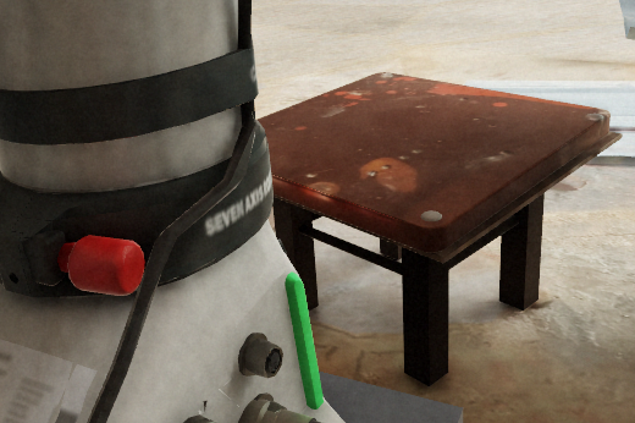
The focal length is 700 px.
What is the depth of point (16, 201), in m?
0.260
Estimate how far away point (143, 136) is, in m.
0.247
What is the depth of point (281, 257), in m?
0.299
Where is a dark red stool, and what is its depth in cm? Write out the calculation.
Position in the image: (343, 148)
Edge pixels: (265, 116), (540, 260)
Size in pixels = √((540 - 265)² + (260 - 116)²) = 310 px
Actual size ≈ 31.4 cm
Distance from the camera = focal length · actual size / size in pixels = 700 · 31.4 / 310 = 70.9 cm
